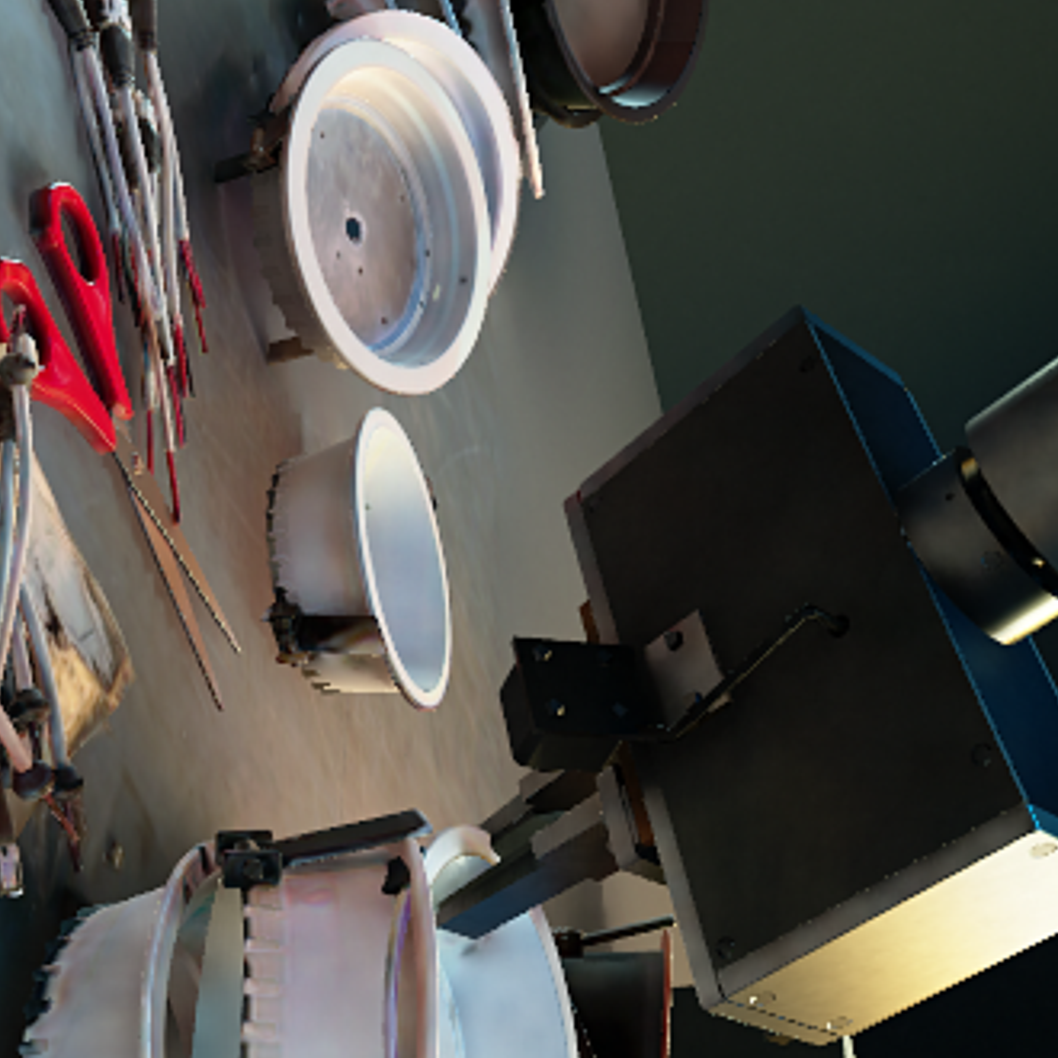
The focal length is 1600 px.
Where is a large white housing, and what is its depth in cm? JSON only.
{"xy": [383, 286], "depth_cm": 69.8}
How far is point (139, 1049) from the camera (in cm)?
36.4
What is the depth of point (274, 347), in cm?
67.9
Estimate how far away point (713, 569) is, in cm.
38.2
